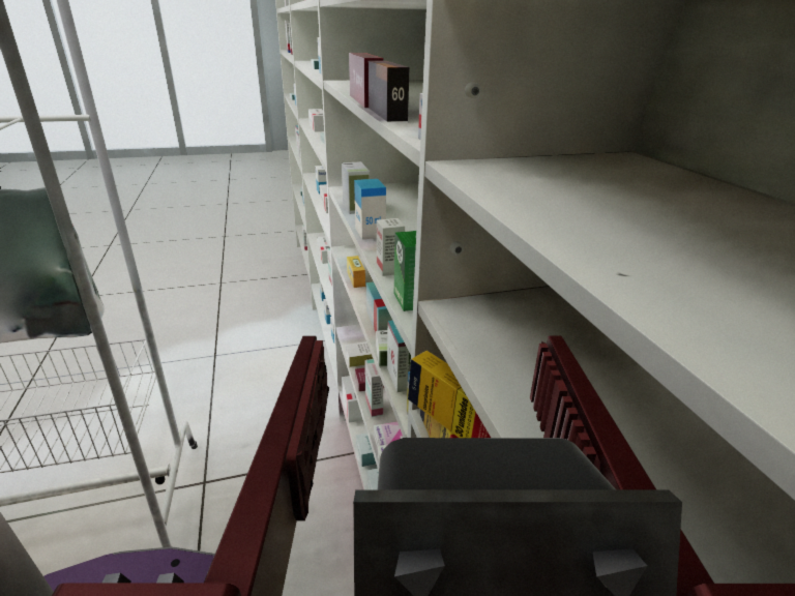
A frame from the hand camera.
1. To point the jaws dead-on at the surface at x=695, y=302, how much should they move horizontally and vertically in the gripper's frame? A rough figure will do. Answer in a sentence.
The alignment correction needed for the surface at x=695, y=302 in the gripper's frame is 12 cm right and 2 cm down.
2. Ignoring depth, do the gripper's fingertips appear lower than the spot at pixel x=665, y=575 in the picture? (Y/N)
N.
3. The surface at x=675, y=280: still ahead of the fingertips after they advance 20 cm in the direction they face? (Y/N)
N
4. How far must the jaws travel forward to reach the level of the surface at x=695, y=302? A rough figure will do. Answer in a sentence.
Along the gripper's pointing direction, the surface at x=695, y=302 lies ahead of the fingertips by 7 cm.
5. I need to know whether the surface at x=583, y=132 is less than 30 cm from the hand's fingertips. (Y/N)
N
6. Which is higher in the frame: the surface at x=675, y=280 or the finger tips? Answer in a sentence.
In the frame, the surface at x=675, y=280 appears higher than the finger tips.
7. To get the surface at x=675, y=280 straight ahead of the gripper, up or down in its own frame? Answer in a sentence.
In the gripper's own frame, pointing straight at the surface at x=675, y=280 requires the gripper to move down.
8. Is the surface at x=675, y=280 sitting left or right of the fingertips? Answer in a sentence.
The surface at x=675, y=280 lies to the gripper's right.
